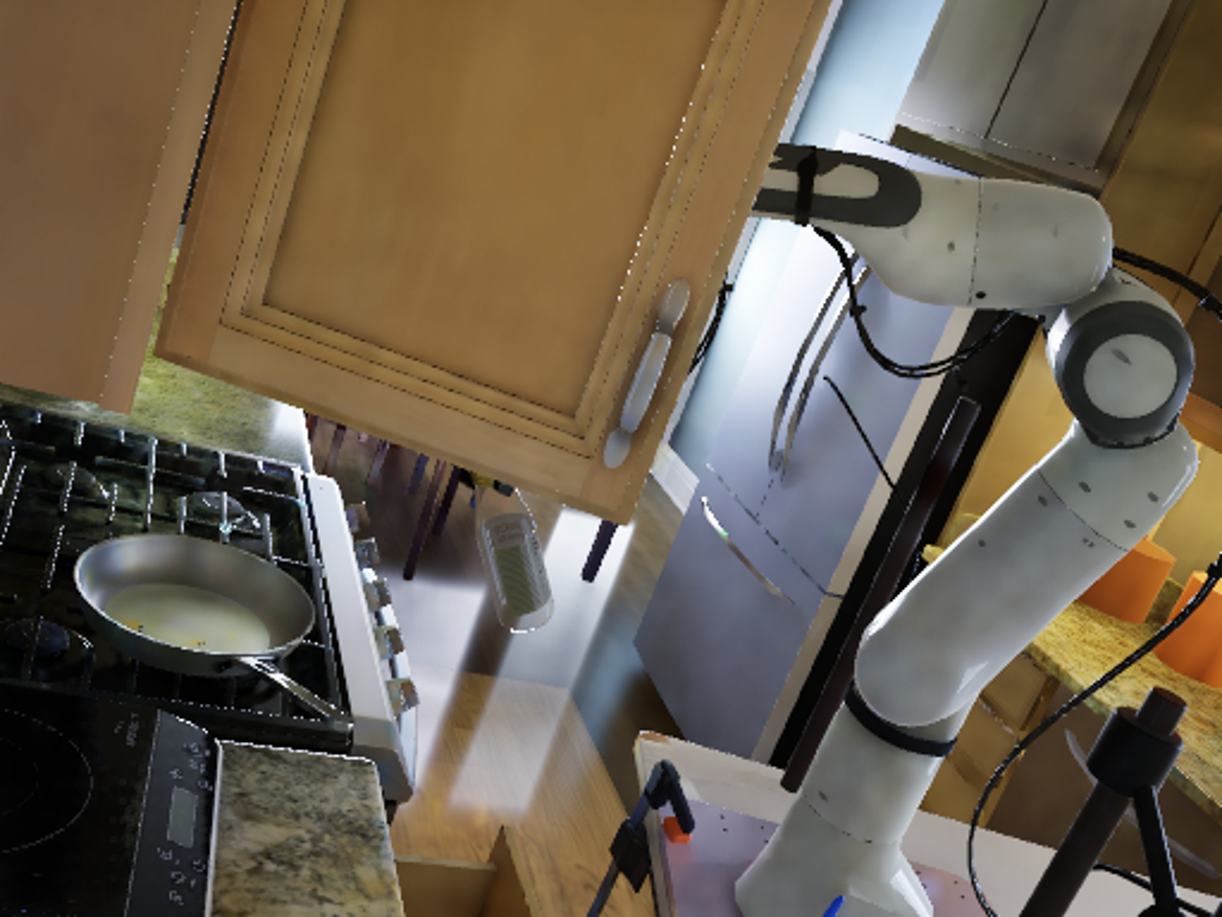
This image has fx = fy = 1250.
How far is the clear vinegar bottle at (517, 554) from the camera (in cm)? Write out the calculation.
Real span: about 5.5 cm
Endpoints: (482, 563), (541, 549)
Span in the image = sqrt((541 - 482)^2 + (563 - 549)^2) = 61 px
Distance from the camera = focal length * real span / span in the image = 1250 * 5.5 / 61 = 112.7 cm
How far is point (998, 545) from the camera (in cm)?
111.4
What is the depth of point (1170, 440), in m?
1.055
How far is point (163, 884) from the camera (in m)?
1.021
